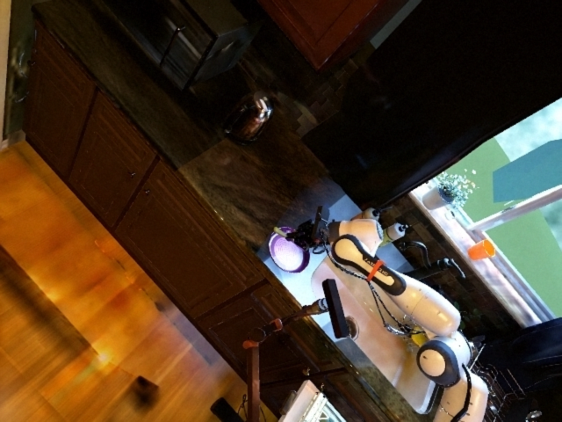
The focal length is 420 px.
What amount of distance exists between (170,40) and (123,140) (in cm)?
41.4

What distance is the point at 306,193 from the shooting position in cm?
177.6

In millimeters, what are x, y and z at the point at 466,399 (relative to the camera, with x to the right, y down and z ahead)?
(486, 492, 1087)

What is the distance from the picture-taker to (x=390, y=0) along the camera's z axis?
1.11m

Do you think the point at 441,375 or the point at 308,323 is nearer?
the point at 441,375

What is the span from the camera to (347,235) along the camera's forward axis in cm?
131.6

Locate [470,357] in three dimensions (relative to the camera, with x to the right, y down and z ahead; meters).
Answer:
(0.546, 0.422, 1.201)

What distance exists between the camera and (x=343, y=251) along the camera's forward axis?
1.28 metres

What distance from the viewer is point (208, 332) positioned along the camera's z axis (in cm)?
206.1

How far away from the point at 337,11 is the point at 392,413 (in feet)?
4.55

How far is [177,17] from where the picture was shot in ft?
4.70

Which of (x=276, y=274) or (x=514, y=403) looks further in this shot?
(x=514, y=403)

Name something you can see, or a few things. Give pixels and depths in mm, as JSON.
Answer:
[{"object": "orange cup", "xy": [486, 248], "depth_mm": 1752}, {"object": "kettle", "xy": [253, 116], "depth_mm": 1552}, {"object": "dish soap bottle", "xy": [389, 231], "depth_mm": 1742}, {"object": "faucet", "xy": [443, 264], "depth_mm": 1723}, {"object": "large potted plant", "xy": [431, 200], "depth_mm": 1693}]

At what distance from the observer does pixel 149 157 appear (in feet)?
5.07

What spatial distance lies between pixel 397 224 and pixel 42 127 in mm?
1627

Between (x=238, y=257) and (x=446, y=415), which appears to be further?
(x=238, y=257)

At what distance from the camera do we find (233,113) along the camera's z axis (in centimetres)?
151.4

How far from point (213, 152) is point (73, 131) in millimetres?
641
